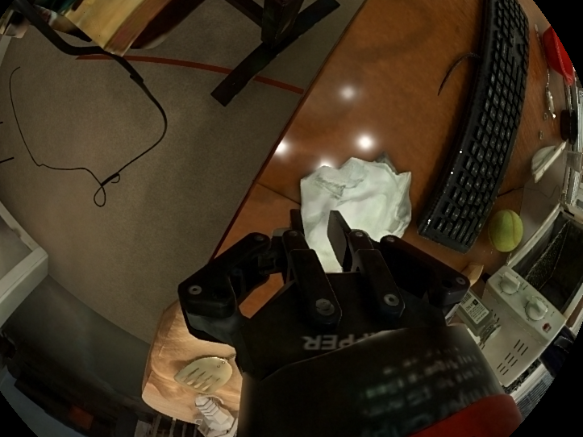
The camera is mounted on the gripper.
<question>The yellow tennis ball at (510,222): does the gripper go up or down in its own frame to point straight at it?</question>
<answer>For pointing at the yellow tennis ball at (510,222), the required vertical shift in the gripper's frame is down.</answer>
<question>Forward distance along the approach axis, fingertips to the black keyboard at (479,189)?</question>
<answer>0.045 m.</answer>
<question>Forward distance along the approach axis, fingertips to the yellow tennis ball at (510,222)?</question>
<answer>0.022 m.</answer>
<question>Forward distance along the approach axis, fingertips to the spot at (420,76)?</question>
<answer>0.055 m.</answer>
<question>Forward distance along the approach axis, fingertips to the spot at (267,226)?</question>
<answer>0.041 m.</answer>
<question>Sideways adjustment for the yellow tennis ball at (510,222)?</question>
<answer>Best guess: 0.301 m to the right.</answer>
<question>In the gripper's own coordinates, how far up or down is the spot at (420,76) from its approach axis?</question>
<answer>In gripper coordinates, the vertical correction needed to align with the spot at (420,76) is 0.132 m up.</answer>
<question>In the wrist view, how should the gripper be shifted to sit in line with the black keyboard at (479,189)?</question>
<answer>The offset is 0.226 m to the right and 0.017 m up.</answer>
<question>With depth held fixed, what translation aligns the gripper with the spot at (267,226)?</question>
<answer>Go 0.037 m to the left and 0.025 m down.</answer>
